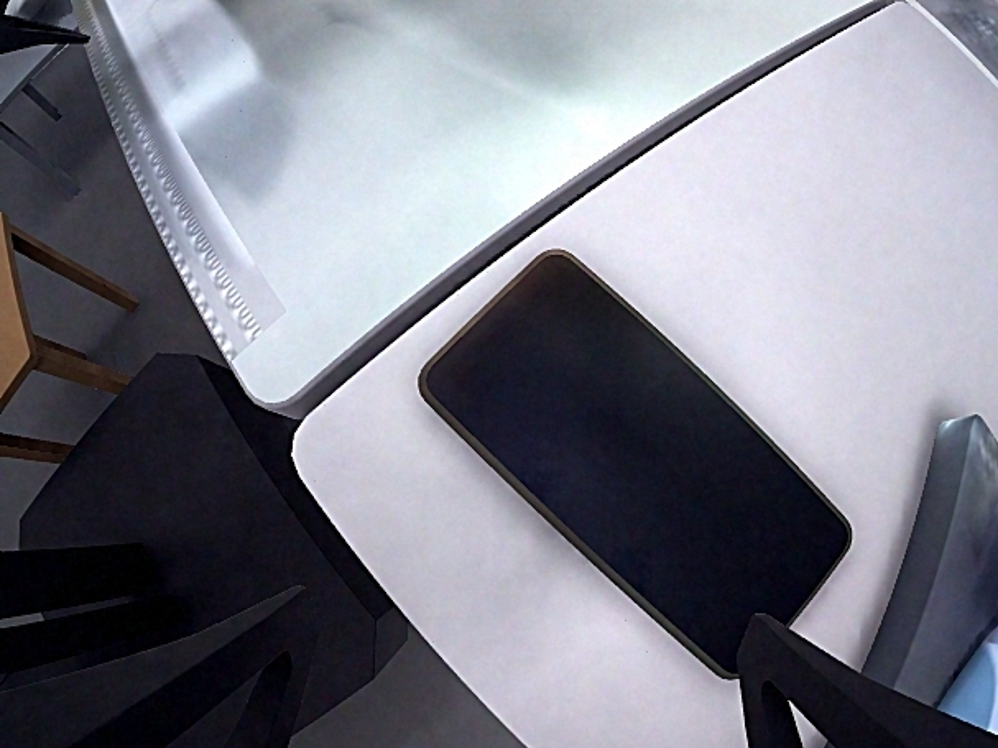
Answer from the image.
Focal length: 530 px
(1) From the wrist camera, does the black phone @ <697, 497> show up left or right of the gripper?
Solution: right
(2) From the wrist camera, does pixel <755, 410> show up left or right of the gripper?
Solution: right
(3) From the wrist camera, does pixel <444, 561> show up left or right of the gripper?
Solution: left
(4) From the wrist camera, does pixel <275, 4> show up left or right of the gripper?
Solution: left
(5) Let me know the depth of the black phone @ <697, 497>.
Solution: 174 mm
(6) Pixel <275, 4> — depth?
Solution: 235 mm
(7) How much up or down, in end-effector terms, separates the jaws' aim from pixel <275, 4>?
Solution: 224 mm up
